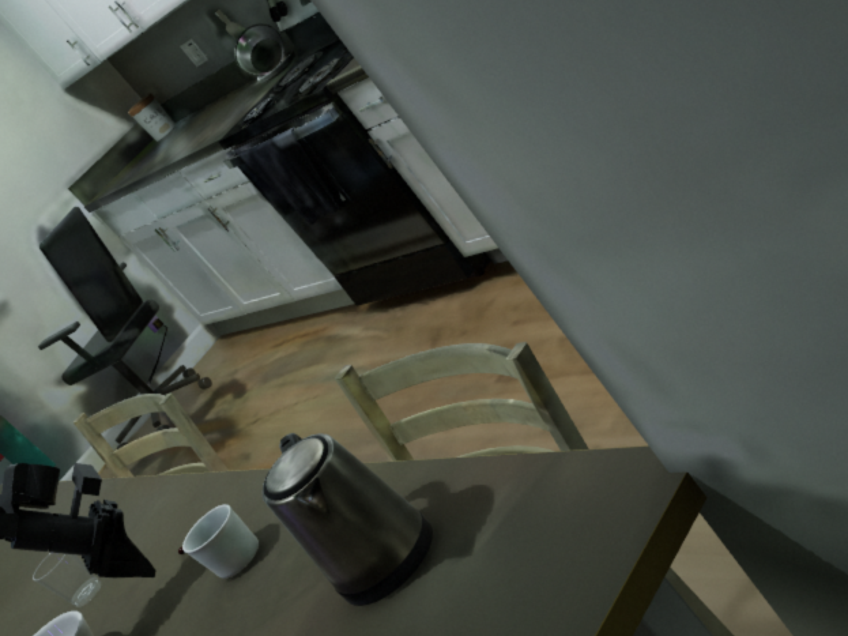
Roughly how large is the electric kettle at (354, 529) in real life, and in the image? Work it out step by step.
Physical span ≈ 19.1 cm
Endpoints: (276, 461), (397, 567)
Span in pixels = √((397 - 276)² + (567 - 461)²) = 161 px
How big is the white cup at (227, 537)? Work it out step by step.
Physical span ≈ 8.2 cm
Endpoints: (202, 563), (243, 522)
Span in pixels = √((243 - 202)² + (563 - 522)²) = 58 px
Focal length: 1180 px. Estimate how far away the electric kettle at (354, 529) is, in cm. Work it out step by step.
Depth = focal length · physical span / span in pixels = 1180 · 19.1 / 161 = 140.0 cm
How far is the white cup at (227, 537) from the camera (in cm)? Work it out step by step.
Depth = focal length · physical span / span in pixels = 1180 · 8.2 / 58 = 166.8 cm
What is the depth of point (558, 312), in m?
1.128
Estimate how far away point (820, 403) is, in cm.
103.6
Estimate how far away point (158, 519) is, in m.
2.071
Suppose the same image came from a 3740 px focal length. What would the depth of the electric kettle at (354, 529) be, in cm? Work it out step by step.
Depth = focal length · physical span / span in pixels = 3740 · 19.1 / 161 = 443.7 cm
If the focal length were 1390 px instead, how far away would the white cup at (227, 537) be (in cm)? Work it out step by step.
Depth = focal length · physical span / span in pixels = 1390 · 8.2 / 58 = 196.5 cm
